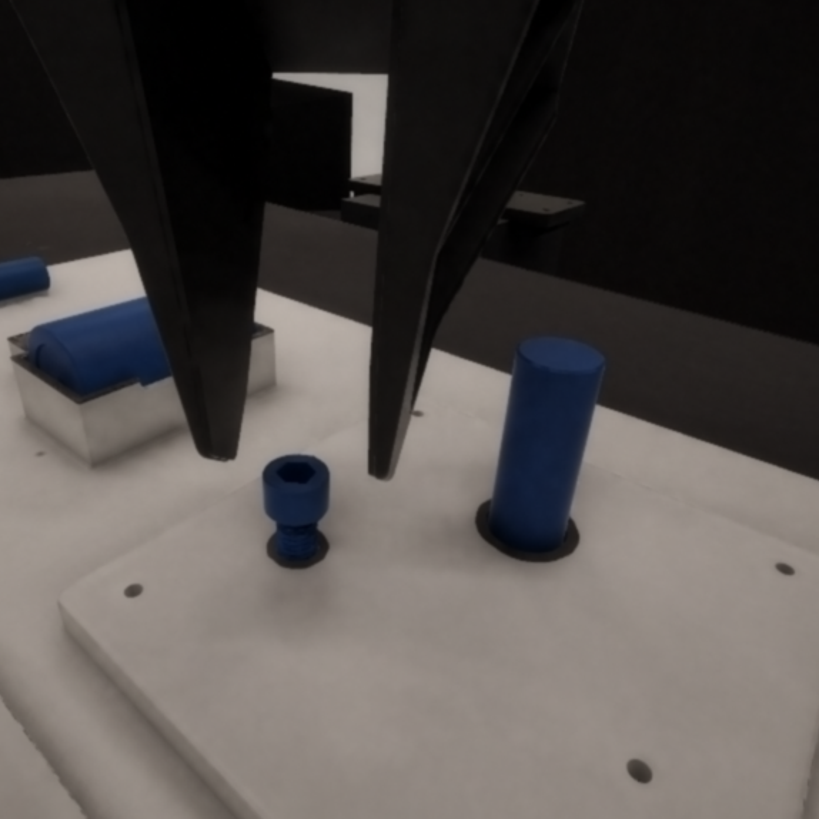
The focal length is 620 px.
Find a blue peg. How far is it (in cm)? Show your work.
Pixel: (537, 492)
Endpoints: (528, 552), (563, 338)
Apparent span = √((563 − 528)² + (552 − 338)²) = 217 px
Real span ≈ 4.4 cm
Depth = focal length × real span ÷ apparent span = 620 × 4.4 ÷ 217 = 12.6 cm
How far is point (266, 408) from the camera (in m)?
0.194
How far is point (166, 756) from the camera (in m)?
0.097
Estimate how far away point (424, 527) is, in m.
0.133
